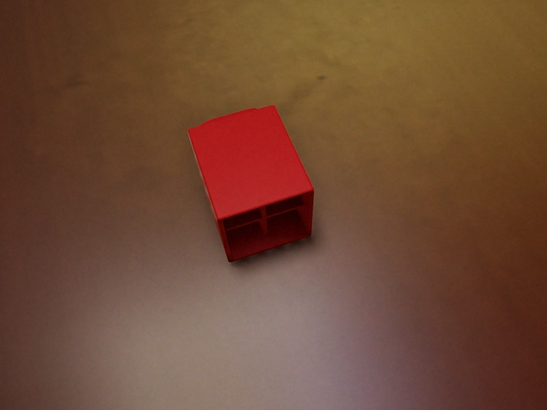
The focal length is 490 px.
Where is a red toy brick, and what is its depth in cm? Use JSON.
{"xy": [270, 189], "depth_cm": 15.4}
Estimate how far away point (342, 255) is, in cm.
17.6
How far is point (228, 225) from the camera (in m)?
0.165
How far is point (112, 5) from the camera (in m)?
0.253
